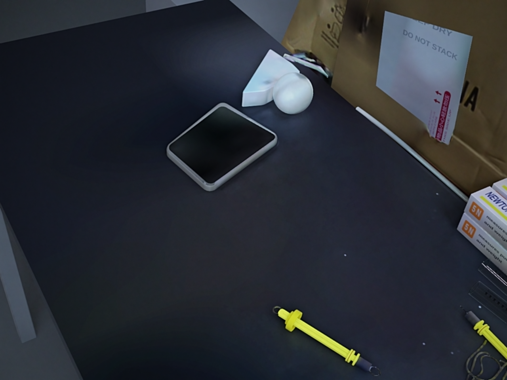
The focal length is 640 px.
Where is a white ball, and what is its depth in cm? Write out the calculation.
Location: (299, 96)
Edges: (292, 72), (292, 113)
Apparent span = 113 - 72 = 41 px
Real span: about 5.9 cm
Distance from the camera = focal length * real span / apparent span = 640 * 5.9 / 41 = 92.1 cm
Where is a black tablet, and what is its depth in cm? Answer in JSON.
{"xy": [205, 139], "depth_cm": 87.0}
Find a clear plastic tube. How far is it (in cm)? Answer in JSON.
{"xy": [483, 295], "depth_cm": 70.1}
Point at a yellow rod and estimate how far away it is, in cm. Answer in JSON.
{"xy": [363, 363], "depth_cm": 63.4}
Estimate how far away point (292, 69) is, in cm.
99.1
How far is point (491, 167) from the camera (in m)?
0.801
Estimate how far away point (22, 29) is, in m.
2.474
